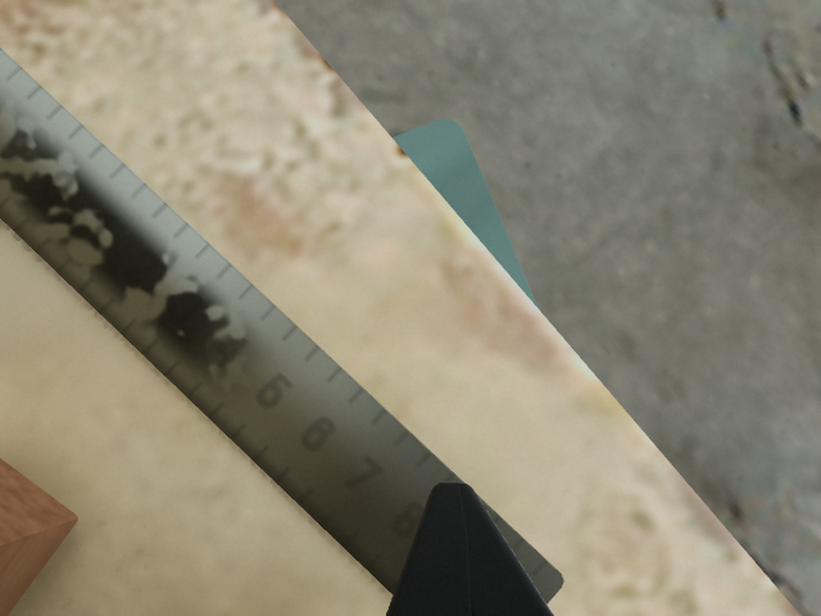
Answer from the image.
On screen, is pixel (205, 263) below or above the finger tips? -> above
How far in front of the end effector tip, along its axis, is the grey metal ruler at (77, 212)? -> 0.047 m
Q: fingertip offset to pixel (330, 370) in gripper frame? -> 0.018 m to the left, 0.002 m up, 0.032 m forward
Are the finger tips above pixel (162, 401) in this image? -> no
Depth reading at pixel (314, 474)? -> 0.129 m
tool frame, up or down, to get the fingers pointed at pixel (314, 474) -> down
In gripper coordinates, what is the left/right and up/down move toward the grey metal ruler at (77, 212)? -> 0.061 m to the left, 0.023 m up
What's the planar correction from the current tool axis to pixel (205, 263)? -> 0.039 m to the left, 0.016 m up
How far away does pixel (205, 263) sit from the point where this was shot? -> 0.132 m
